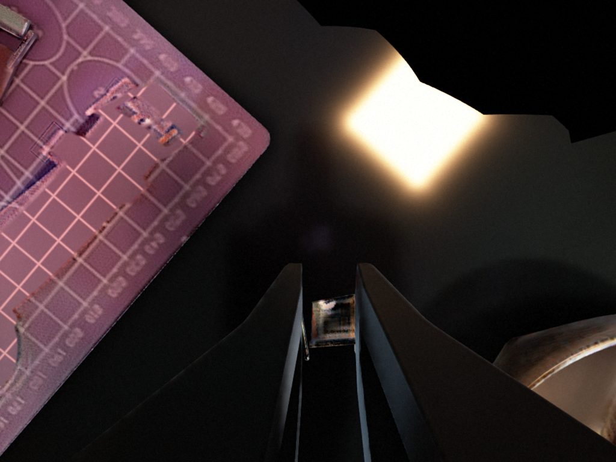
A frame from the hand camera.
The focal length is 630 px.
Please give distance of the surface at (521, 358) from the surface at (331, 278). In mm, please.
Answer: 64mm.
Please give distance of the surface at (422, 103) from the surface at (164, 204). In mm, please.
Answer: 87mm.
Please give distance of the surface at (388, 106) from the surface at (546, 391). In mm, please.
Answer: 98mm.
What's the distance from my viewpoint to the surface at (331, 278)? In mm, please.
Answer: 203mm.
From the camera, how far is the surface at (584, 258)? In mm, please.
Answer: 203mm.
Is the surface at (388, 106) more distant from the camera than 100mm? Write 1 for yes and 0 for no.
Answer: 1
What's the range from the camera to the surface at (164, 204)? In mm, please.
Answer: 197mm.
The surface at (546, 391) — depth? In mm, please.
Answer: 186mm.
